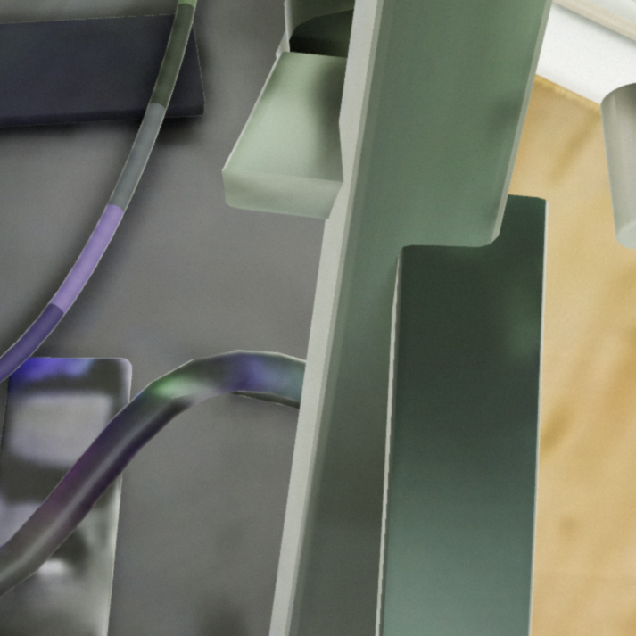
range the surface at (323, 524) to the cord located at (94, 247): 11.1 inches
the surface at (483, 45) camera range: 17.6 inches
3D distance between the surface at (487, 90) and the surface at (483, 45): 0.5 inches
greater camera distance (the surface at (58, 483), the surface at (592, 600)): the surface at (592, 600)
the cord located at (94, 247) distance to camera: 33.4 inches
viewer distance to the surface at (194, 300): 33.7 inches
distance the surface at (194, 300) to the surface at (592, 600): 32.9 inches
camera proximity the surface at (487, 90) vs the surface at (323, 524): the surface at (487, 90)
